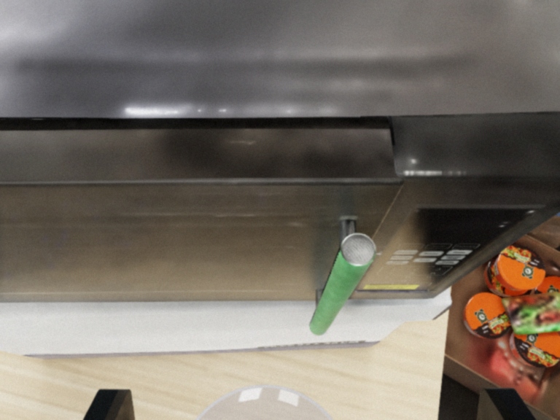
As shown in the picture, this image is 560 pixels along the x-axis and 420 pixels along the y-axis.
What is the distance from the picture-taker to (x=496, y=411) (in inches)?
4.35

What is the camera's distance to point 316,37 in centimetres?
20.9

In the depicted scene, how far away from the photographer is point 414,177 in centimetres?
18.8

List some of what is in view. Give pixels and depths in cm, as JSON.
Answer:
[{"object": "green food packet", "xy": [526, 316], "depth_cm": 140.9}, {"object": "noodle bowl", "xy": [526, 275], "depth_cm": 140.2}]

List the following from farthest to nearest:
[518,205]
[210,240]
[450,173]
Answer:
[210,240] → [518,205] → [450,173]

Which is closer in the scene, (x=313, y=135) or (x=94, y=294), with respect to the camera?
(x=313, y=135)

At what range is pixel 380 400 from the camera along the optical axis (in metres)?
0.68

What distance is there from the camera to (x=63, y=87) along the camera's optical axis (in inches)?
7.87

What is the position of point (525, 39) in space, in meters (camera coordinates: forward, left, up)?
(0.210, -0.108, 0.075)

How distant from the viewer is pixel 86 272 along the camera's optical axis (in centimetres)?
31.1

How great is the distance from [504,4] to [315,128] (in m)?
0.11

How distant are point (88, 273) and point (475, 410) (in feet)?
4.63

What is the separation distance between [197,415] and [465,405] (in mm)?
1036

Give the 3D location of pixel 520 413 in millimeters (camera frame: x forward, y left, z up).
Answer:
(108, -54, -46)

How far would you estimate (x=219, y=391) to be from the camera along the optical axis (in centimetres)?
68.7

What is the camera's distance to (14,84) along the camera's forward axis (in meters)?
0.20

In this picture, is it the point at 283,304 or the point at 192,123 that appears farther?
the point at 283,304

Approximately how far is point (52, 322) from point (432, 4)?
1.279 ft
